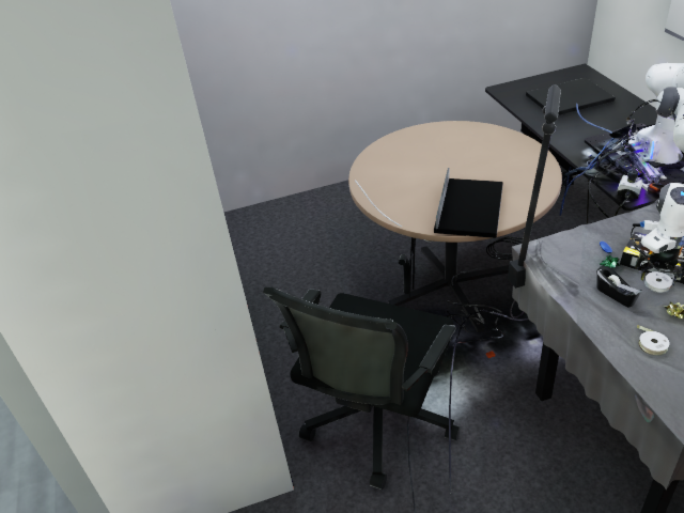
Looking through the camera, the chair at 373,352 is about two hundred fifteen centimetres away.
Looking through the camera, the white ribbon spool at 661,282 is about two hundred twenty centimetres away.
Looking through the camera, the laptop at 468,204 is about two hundred sixty-six centimetres away.
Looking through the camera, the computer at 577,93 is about three hundred twenty-four centimetres away.
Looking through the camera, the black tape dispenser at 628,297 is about two hundred twelve centimetres away.
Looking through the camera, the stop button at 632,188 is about two hundred fifty-seven centimetres away.
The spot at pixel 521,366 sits two hundred ninety-two centimetres from the camera.
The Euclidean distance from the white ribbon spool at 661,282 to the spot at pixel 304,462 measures one hundred forty-nine centimetres.
